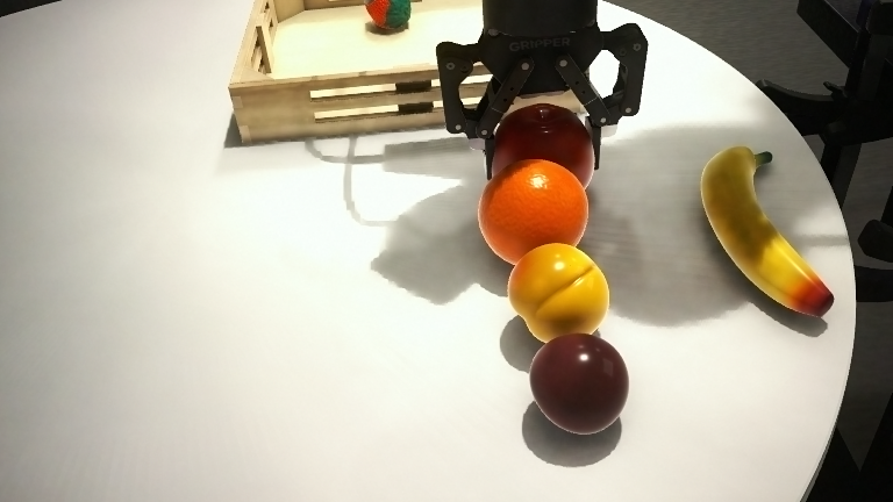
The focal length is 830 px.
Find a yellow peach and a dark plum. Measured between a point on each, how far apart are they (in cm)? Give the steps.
Yellow peach: pixel (556, 300), depth ~ 46.5 cm
Dark plum: pixel (566, 388), depth ~ 42.1 cm
Offset in the image plane ~ 4.2 cm
Depth offset = 46.5 - 42.1 = 4.4 cm
Total distance = sqrt(offset in the image plane**2 + depth offset**2) = sqrt(4.2**2 + 4.4**2) = 6.1 cm
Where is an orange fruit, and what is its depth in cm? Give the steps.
Position in the image: (552, 201)
Edge pixels: (479, 224), (585, 192)
Size in pixels = sqrt((585 - 479)**2 + (224 - 192)**2) = 111 px
True size ~ 7.1 cm
Distance = focal length * true size / size in pixels = 830 * 7.1 / 111 = 53.1 cm
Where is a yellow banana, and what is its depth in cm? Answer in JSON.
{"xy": [737, 202], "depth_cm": 54.3}
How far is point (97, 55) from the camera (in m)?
0.885
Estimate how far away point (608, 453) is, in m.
0.439
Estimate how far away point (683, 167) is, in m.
0.644
